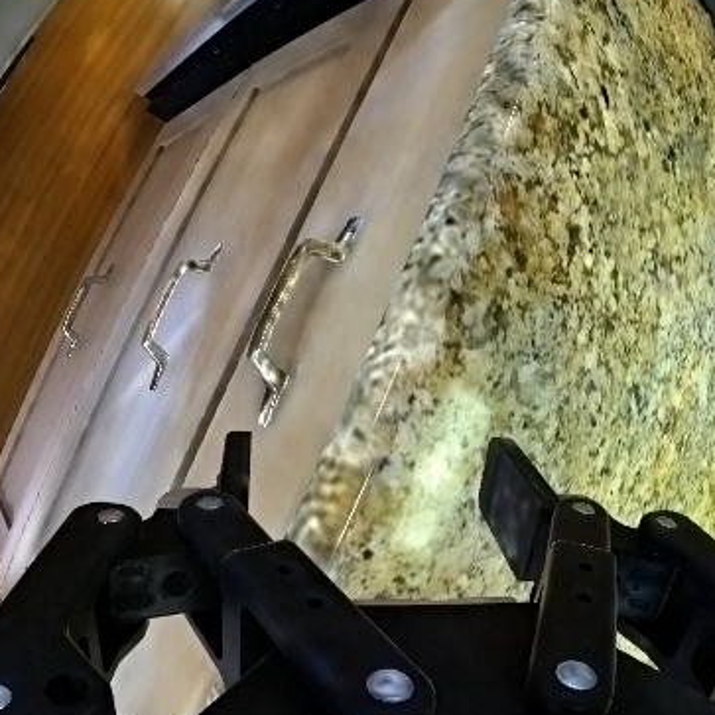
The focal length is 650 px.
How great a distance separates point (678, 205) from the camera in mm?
402

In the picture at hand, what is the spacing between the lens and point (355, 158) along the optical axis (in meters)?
0.41

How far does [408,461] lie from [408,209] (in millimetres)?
142

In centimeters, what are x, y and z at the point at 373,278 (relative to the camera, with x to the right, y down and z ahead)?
(0.8, -4.1, 33.5)

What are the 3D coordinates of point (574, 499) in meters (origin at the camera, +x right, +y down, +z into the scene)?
(0.047, 0.029, 0.131)

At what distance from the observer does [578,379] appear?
0.34 meters

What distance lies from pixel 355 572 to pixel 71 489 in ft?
1.35

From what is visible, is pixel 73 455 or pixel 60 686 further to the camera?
pixel 73 455

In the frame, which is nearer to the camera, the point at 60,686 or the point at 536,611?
the point at 60,686

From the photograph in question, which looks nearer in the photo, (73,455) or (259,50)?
(73,455)

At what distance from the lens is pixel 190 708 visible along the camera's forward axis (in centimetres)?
27.9

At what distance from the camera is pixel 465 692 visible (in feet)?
0.26

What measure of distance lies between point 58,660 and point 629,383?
36.4 centimetres

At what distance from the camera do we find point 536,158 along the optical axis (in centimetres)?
30.3

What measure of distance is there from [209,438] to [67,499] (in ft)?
0.87

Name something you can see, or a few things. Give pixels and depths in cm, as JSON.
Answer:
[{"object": "drawer", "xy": [79, 322], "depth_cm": 82.6}]

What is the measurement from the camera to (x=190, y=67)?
2.859 ft

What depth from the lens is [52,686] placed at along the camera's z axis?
0.07 meters
